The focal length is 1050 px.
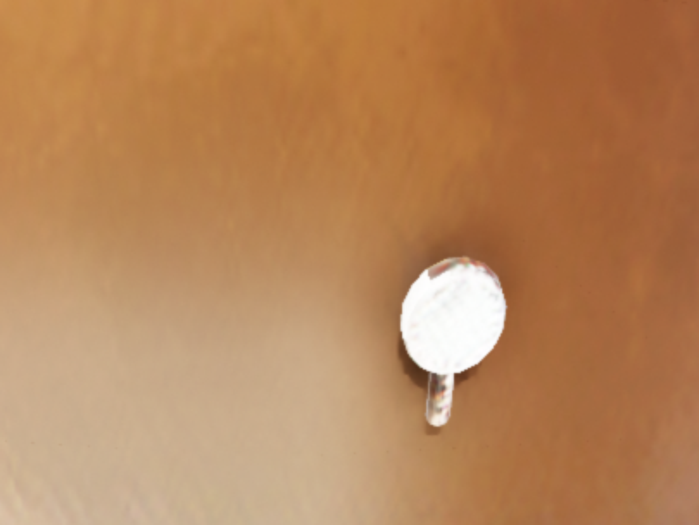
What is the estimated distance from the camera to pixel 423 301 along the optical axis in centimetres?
11.5

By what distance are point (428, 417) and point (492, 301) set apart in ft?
0.06

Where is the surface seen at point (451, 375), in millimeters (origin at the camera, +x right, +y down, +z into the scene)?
(12, 13, 122)

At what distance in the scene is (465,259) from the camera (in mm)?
116

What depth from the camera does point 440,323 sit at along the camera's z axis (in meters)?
0.12

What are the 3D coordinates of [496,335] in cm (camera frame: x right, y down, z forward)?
(1.6, 0.8, 11.7)

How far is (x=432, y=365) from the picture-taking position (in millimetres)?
119

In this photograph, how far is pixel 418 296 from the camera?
0.379ft

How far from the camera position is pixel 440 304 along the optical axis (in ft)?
0.38

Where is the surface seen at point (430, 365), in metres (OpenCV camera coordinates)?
(0.009, 0.012, 0.119)

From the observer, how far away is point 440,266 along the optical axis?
0.382 feet

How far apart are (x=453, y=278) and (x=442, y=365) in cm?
1.1

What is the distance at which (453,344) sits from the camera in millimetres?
118

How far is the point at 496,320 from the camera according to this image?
0.12m
